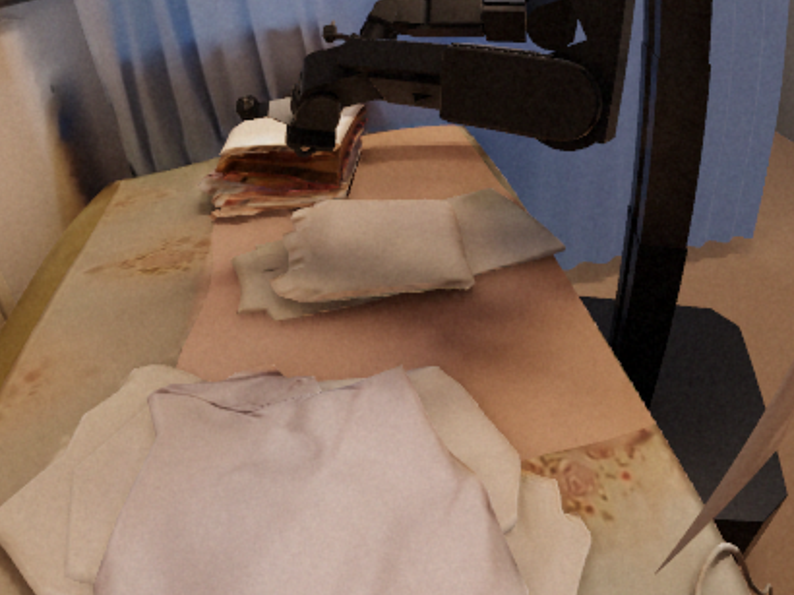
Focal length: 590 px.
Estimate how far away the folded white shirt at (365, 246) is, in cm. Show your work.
Physical span ~ 25.8 cm
Opposite edges: (289, 254), (462, 238)
Span in pixels = sqrt((462 - 289)**2 + (254 - 238)**2) = 174 px
Distance = focal length * physical span / span in pixels = 590 * 25.8 / 174 = 87.5 cm
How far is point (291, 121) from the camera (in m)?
0.75
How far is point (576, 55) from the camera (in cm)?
47.9
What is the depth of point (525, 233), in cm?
86.1
